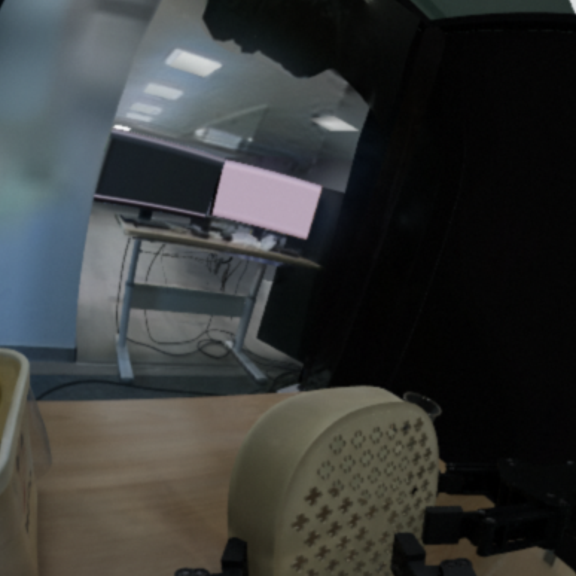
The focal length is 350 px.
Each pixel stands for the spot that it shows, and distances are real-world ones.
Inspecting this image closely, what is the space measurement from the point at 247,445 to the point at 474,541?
11.5 centimetres

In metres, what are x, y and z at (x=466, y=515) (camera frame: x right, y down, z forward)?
(0.085, 0.102, 0.125)

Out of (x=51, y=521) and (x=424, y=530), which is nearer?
(x=424, y=530)

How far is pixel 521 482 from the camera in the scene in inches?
5.58

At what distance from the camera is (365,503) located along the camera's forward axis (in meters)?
0.131

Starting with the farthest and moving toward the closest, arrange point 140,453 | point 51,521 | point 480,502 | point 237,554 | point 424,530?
point 480,502 > point 140,453 > point 51,521 > point 424,530 > point 237,554

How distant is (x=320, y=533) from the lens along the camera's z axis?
0.114 metres

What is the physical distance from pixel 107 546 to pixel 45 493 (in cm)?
9.0

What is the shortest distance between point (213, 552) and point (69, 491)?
0.160 meters

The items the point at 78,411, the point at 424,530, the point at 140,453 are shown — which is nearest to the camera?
the point at 424,530

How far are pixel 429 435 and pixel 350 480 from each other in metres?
0.069

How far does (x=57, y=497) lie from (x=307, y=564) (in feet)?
0.959

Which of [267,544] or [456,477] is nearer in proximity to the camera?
[267,544]

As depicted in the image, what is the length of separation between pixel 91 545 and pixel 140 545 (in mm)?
47

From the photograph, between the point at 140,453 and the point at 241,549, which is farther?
the point at 140,453

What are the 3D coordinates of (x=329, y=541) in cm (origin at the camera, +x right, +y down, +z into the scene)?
(1.7, 10.1, 11.6)

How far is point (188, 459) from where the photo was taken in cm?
37.8

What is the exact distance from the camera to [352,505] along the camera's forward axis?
12.5 cm

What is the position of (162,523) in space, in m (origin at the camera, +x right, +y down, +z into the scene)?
(-0.125, 0.222, 0.273)

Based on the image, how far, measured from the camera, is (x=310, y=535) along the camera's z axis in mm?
109

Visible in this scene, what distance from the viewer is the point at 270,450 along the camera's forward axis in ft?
0.400

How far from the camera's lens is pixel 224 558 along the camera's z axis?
95 millimetres

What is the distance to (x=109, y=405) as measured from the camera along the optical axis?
0.426 meters
